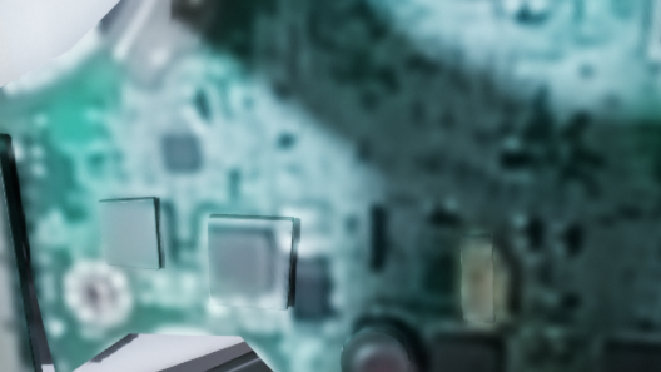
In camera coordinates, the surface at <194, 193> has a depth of 11.5 centimeters.
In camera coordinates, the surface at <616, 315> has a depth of 11.0 centimeters.
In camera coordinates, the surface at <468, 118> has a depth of 10.7 centimeters.
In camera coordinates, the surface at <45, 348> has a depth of 13.0 centimeters.
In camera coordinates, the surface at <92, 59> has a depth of 11.3 centimeters.
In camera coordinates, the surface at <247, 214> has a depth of 11.5 centimeters.
